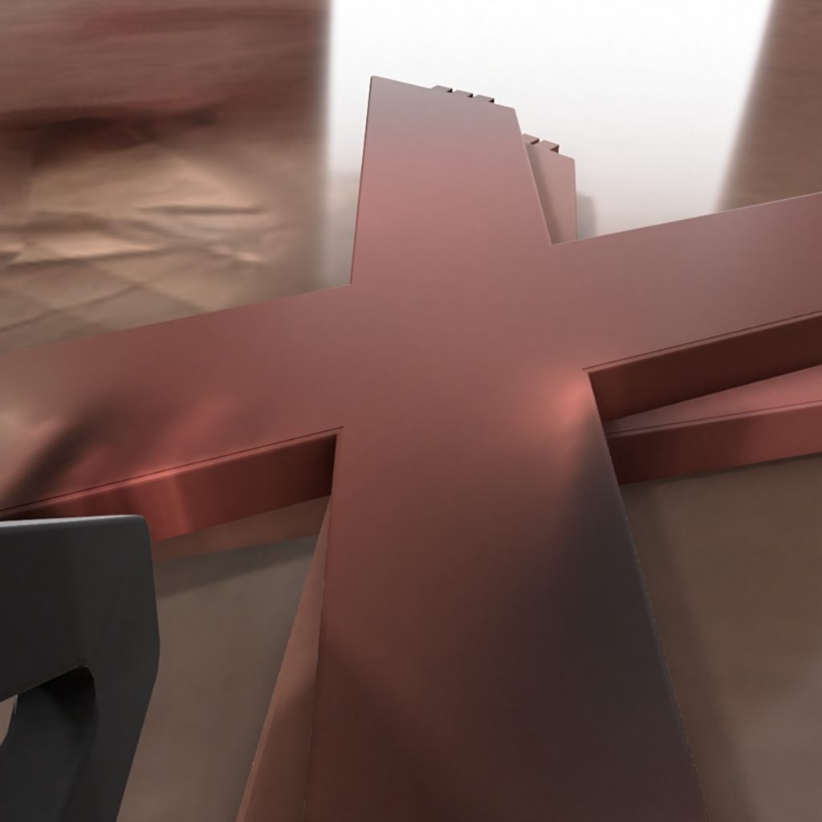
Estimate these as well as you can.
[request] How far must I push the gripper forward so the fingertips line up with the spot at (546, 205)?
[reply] approximately 12 cm
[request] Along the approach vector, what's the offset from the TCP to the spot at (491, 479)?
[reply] approximately 3 cm
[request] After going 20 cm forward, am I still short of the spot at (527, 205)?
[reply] no
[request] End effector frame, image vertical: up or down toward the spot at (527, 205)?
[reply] up
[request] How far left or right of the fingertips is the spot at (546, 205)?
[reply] right: 2 cm
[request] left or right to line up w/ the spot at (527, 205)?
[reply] right
